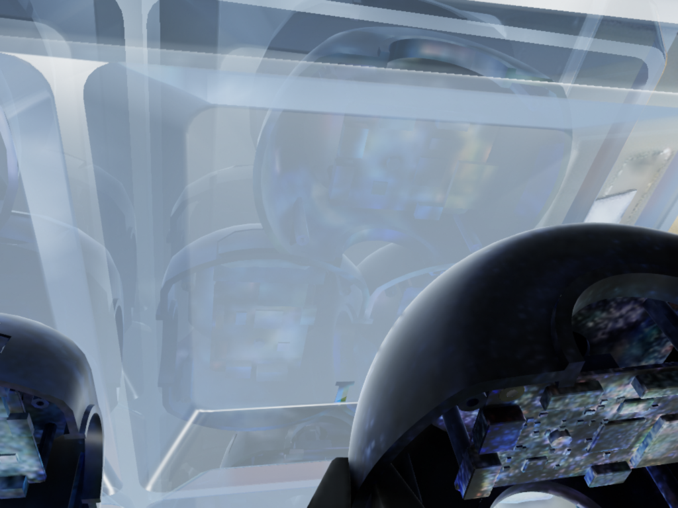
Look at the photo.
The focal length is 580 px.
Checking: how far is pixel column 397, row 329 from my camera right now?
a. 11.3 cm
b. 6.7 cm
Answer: a.
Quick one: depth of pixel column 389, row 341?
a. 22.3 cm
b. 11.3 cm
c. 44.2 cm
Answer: b.
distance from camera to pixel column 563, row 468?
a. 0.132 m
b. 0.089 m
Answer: a.
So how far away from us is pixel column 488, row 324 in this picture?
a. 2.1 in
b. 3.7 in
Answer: b.
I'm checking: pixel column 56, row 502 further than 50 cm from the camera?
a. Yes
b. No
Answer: b.
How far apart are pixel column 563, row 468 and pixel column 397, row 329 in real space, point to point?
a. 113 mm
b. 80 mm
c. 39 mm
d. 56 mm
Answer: d.
